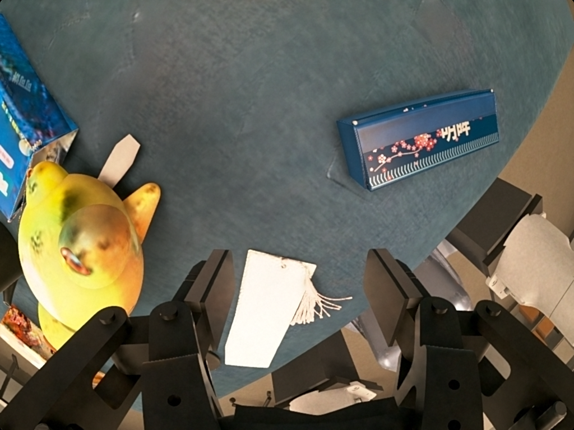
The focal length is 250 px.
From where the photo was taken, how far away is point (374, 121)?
0.15 m

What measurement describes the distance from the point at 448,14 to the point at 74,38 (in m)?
0.34

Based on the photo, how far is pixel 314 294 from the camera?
0.25m

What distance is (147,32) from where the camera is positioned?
0.13m

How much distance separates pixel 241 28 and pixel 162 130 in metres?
0.10

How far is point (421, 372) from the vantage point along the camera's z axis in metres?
0.04

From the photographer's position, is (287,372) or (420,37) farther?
(287,372)

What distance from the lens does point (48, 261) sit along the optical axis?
95 mm

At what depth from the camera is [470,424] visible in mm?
21

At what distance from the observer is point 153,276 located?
0.739 feet

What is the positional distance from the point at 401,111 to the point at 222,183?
0.15 m

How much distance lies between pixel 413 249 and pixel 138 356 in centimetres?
28.4

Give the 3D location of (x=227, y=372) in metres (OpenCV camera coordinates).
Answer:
(-0.093, 0.247, 0.325)

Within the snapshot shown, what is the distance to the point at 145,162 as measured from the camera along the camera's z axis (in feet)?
0.57

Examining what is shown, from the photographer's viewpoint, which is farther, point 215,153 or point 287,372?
point 287,372

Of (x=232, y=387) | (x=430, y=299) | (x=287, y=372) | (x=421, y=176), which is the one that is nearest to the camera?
(x=430, y=299)

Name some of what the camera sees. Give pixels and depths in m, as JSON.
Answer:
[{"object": "white bookmark", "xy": [263, 286], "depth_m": 0.248}, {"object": "blue box", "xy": [396, 151], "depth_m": 0.165}, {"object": "yellow plush toy", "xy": [91, 225], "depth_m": 0.102}]

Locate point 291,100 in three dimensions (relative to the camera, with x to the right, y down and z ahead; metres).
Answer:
(0.004, -0.087, 0.173)
